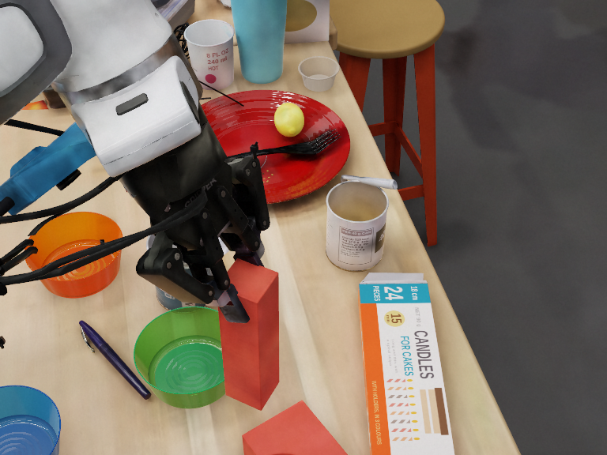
- Work out how far the white container @ (x=363, y=241) is from the camera's viewpoint.
[1] 47 cm
[2] 102 cm
- 2
- Distance of the teal tumbler @ (x=265, y=57) from camera < 250 cm?
[1] Yes
[2] No
- 1
- Compute the depth of the surface at (x=469, y=434) in camera coordinates.
[1] 89 cm
[2] 153 cm
- 1
- Is the surface at (x=121, y=144) further away from the camera than the red block @ (x=243, y=366)?
[1] No
[2] Yes
- 1
- Is distance camera to the black fork @ (x=292, y=148) smaller than 90 cm?
[1] No
[2] Yes
- 1
